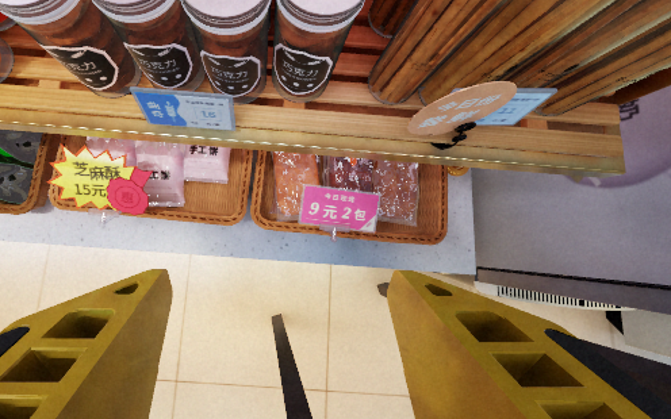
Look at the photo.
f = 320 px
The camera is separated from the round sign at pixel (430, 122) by 331 mm.
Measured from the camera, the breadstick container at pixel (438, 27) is 248 mm away.
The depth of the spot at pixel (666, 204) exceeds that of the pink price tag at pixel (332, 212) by 95 mm.
